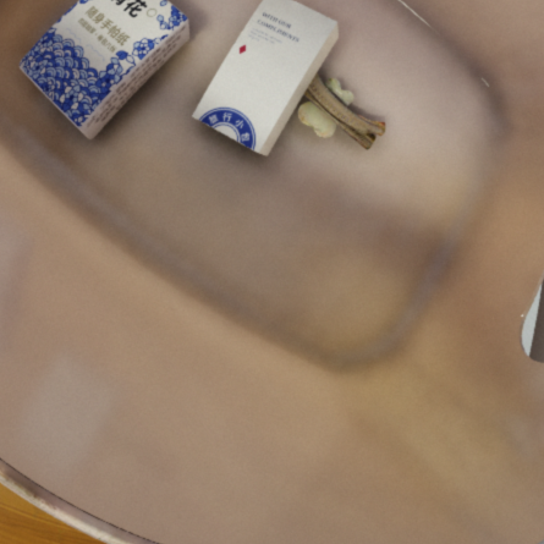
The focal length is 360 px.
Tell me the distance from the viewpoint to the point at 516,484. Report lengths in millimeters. 69 mm
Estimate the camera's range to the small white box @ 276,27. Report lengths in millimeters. 107 mm
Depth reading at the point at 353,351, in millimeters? 155 mm
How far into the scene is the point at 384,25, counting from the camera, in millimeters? 138 mm
